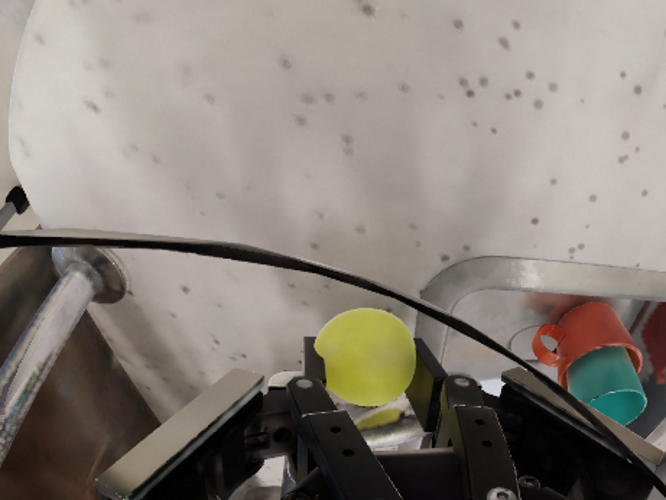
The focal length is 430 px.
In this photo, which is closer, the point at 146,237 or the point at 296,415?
the point at 146,237

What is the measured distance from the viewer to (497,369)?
0.29m

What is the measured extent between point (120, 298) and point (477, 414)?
17.2 centimetres

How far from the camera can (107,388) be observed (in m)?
0.23

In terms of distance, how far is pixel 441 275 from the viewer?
16.1 cm

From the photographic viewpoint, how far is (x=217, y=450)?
9.0 centimetres

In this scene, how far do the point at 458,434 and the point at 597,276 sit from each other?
0.10 metres

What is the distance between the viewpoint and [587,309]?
0.24 meters

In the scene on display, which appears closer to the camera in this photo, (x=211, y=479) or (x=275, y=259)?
(x=275, y=259)

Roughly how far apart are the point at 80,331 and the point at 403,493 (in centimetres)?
19.9

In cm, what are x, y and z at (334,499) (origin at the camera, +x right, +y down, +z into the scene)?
(0.1, 4.9, 7.5)

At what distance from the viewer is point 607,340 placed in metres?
0.21

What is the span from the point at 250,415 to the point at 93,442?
0.17 meters

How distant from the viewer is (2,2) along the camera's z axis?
57.8cm

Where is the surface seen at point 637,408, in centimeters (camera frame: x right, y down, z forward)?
(18.6, 8.7, 20.0)

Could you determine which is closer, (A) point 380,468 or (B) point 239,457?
(A) point 380,468

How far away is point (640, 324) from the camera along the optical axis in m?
0.24
